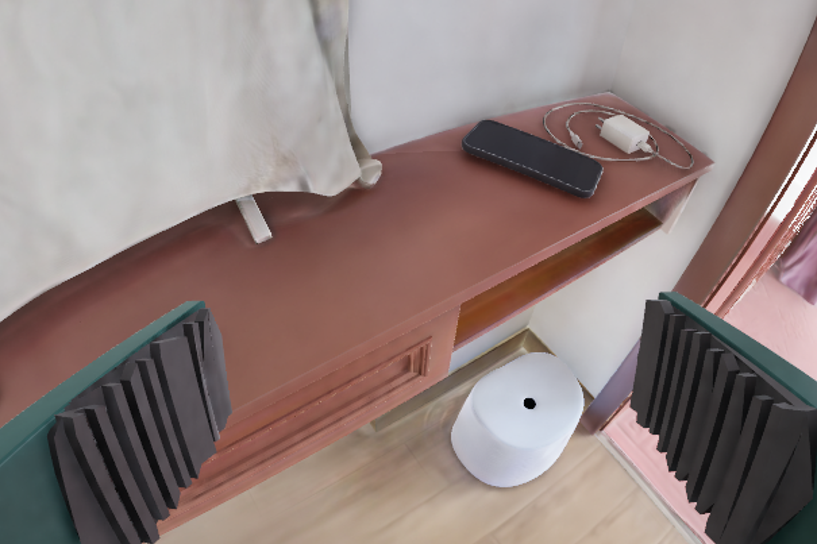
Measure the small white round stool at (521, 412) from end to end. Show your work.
Physical span ≈ 34.2 cm
Edge pixels: (483, 481), (553, 355)
Span in pixels = √((553 - 483)² + (481 - 355)²) = 144 px
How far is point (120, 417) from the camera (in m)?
0.049
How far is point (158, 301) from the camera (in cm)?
37.1
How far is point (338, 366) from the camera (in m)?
0.360
